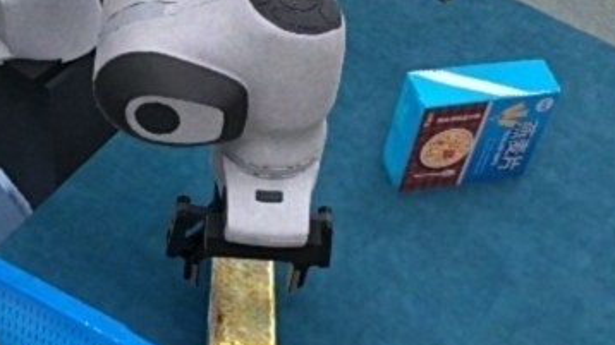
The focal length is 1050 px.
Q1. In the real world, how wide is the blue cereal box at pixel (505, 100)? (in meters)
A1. 0.179 m

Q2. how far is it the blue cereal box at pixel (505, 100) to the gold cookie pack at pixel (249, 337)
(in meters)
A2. 0.401 m

